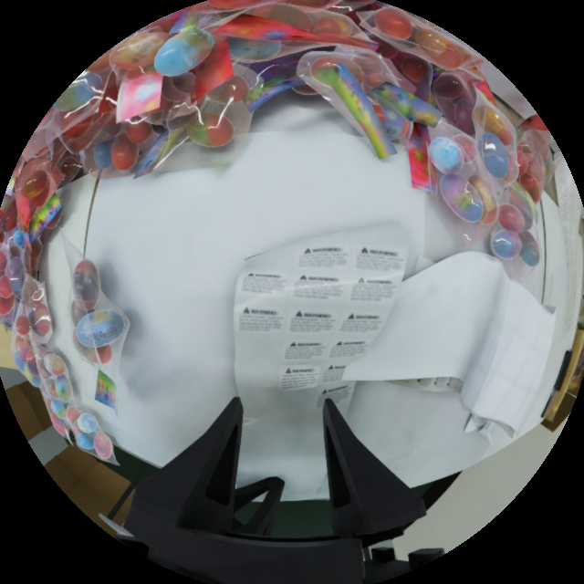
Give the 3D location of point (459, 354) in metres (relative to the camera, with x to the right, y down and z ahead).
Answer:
(0.139, 0.052, 0.129)

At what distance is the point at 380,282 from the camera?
0.363ft

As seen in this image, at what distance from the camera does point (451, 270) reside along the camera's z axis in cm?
12.6

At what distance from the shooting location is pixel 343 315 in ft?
0.39

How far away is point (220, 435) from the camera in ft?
0.23

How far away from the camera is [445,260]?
12.6cm

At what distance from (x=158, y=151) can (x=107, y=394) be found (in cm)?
17.8

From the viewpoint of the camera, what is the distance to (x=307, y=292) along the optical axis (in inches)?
4.50

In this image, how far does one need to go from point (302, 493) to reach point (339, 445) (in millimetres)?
187

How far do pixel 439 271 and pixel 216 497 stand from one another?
199mm

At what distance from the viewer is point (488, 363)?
99 mm

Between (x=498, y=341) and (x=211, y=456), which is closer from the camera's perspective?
(x=211, y=456)

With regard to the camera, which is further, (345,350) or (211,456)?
(345,350)

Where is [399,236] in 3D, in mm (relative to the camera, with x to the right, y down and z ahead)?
(67, -34, 116)

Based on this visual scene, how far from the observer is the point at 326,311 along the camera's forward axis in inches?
4.66

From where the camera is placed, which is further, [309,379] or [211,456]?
[309,379]

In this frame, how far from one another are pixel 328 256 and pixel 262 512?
0.669 feet

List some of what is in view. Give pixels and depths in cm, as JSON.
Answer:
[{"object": "packet", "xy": [217, 67], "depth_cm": 6.7}]
